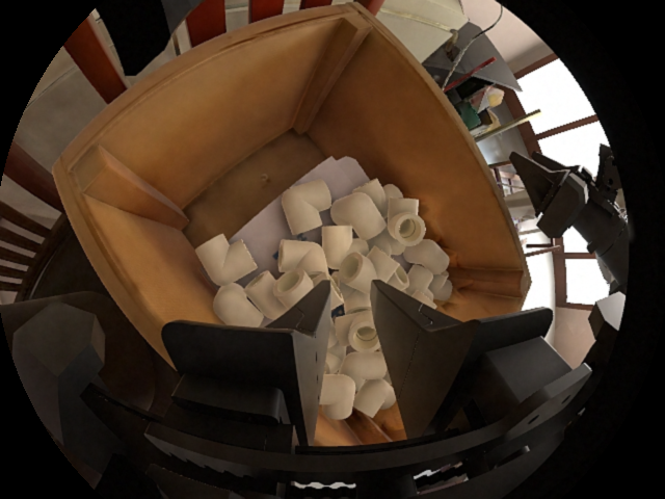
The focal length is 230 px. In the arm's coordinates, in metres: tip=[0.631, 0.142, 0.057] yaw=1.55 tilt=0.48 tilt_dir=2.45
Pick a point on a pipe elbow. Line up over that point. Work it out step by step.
Pipe elbow: at (368, 213)
Going straight down, the gripper lands at: (307, 275)
Gap right in the picture ≈ 0.064 m
Gap up in the picture ≈ 0.060 m
Picture right, in the arm's axes = (cos(yaw), sin(yaw)) = (cos(1.55), sin(1.55)) = (0.021, 1.000)
Picture up, in the arm's axes = (-sin(yaw), cos(yaw)) = (-1.000, 0.021)
Move = gap right × picture right + gap up × picture up = 0.064 × (0.021, 1.000) + 0.060 × (-1.000, 0.021) = (-0.059, 0.065) m
New position = tip + move = (0.631, 0.142) + (-0.059, 0.065) = (0.572, 0.207) m
Length of the move = √((-0.059)² + 0.065²) = 0.088 m
Already lined up (within 0.02 m)? 0.088 ≥ 0.02, so no
